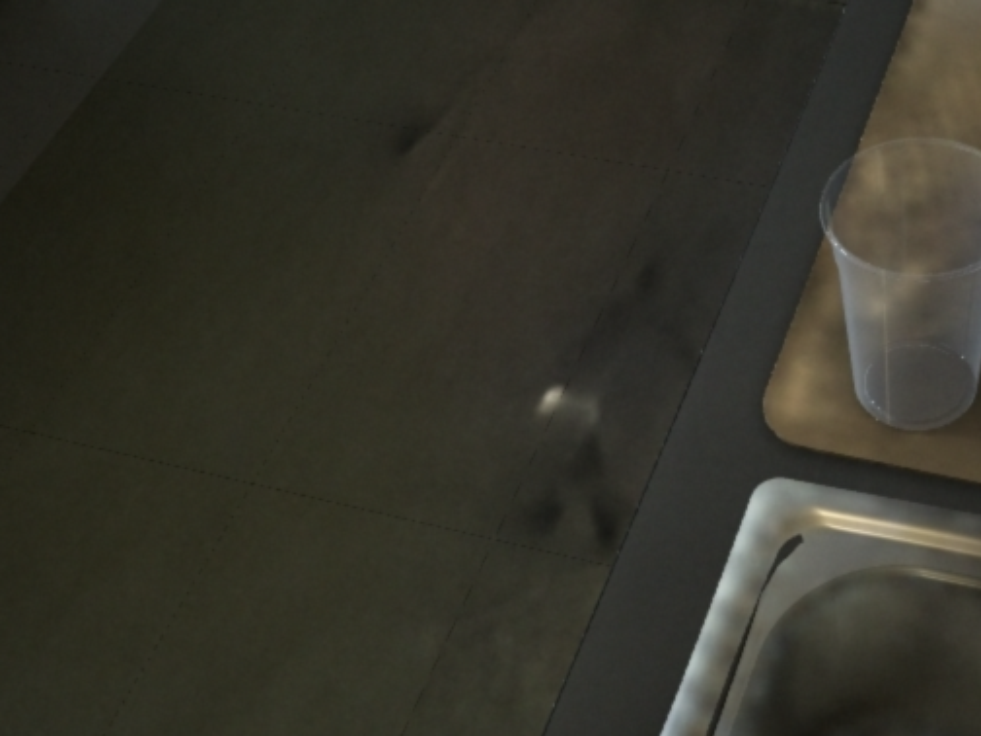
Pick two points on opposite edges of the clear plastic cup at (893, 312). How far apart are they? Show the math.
Actual span ≈ 13.2 cm
Edge pixels: (868, 410), (940, 138)
Span in the image = √((940 − 868)² + (410 − 138)²) = 281 px
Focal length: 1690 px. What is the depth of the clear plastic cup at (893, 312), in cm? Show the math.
Depth = focal length × actual span / span in the image = 1690 × 13.2 / 281 = 79.4 cm
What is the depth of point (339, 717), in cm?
172.1
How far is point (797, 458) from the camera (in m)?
0.801
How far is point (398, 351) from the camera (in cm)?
203.2
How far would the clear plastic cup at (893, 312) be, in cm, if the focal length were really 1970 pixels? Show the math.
Depth = focal length × actual span / span in the image = 1970 × 13.2 / 281 = 92.5 cm
